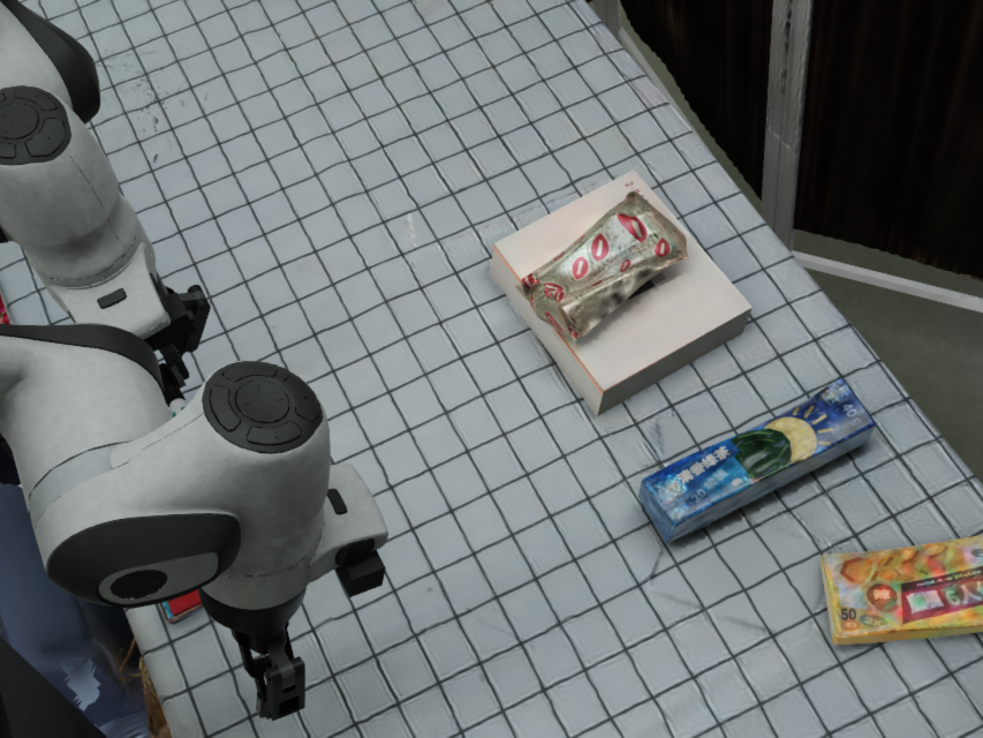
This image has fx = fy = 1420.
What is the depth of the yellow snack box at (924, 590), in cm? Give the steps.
Physical size: about 7.9 cm
Opposite edges: (919, 545), (930, 637)
Size in the image = sqrt((930 - 919)^2 + (637 - 545)^2) = 93 px
Distance = focal length * physical size / size in the image = 1420 * 7.9 / 93 = 120.6 cm
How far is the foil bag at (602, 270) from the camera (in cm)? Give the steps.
Physical size: about 15.6 cm
Opposite edges: (541, 319), (667, 218)
Size in the image = sqrt((667 - 541)^2 + (319 - 218)^2) = 161 px
Distance = focal length * physical size / size in the image = 1420 * 15.6 / 161 = 137.6 cm
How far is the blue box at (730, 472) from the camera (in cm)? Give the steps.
Physical size: about 21.3 cm
Opposite edges: (648, 514), (864, 406)
Size in the image = sqrt((864 - 648)^2 + (514 - 406)^2) = 241 px
Distance = focal length * physical size / size in the image = 1420 * 21.3 / 241 = 125.5 cm
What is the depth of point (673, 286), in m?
1.345
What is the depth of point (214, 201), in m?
1.497
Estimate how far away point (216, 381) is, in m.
0.830
